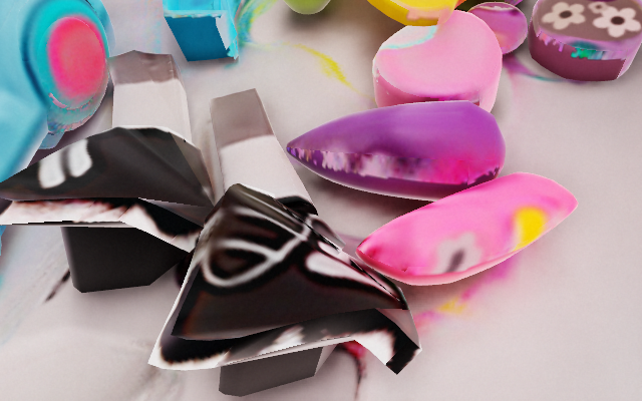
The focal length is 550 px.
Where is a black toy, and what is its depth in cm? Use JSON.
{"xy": [112, 218], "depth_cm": 12.7}
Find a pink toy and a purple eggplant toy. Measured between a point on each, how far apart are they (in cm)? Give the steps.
Pink toy: pixel (413, 258), depth ≈ 12.5 cm
Purple eggplant toy: pixel (439, 161), depth ≈ 13.7 cm
Gap in the image plane ≈ 2.4 cm
Depth gap = 13.7 − 12.5 = 1.2 cm
Distance = √(gap in the image plane² + depth gap²) = √(2.4² + 1.2²) = 2.7 cm
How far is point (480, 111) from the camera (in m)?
0.141
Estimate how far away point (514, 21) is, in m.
0.178
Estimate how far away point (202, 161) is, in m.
0.157
